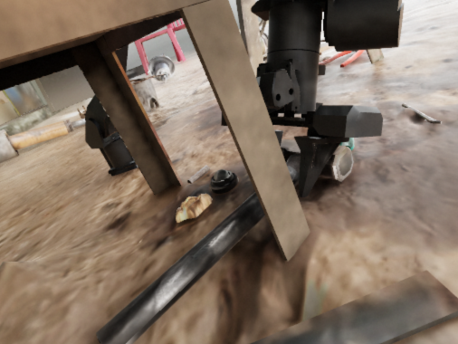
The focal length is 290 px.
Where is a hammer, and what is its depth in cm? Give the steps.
Location: (179, 276)
Edge pixels: (172, 264), (192, 285)
Span in pixels = √((192 - 172)² + (285 - 264)²) = 29 px
Physical span ≈ 2.6 cm
Distance = focal length · physical span / span in pixels = 290 · 2.6 / 29 = 26.0 cm
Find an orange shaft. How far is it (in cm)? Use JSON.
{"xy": [39, 137], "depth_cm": 140.5}
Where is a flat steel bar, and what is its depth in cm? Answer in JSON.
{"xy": [375, 310], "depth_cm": 18.9}
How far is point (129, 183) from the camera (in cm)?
55.5
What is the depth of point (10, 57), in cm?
12.5
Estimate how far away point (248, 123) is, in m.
0.211
